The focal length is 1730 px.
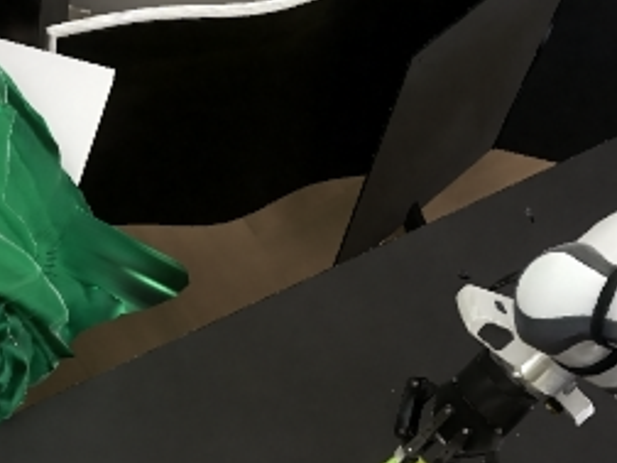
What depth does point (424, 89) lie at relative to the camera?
7.964 ft

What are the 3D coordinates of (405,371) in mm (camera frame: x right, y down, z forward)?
(105, 151, 1880)

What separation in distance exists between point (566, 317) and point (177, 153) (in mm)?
1281

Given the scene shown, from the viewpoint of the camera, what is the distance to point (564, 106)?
2883 mm

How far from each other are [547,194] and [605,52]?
78.1 centimetres

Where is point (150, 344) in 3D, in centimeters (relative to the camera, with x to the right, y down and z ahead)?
(-24.6, 17.6, 269.8)

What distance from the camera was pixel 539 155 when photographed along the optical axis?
3007 mm

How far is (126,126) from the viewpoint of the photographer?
2556 mm

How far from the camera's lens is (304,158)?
9.217ft

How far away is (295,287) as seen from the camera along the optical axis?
1.910 meters

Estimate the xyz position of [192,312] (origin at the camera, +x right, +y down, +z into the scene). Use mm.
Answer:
(-184, 128, 2740)

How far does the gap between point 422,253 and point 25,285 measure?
0.467m

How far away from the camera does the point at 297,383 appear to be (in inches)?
72.80

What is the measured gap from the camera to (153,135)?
101.93 inches

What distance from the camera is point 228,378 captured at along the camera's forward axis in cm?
183.8
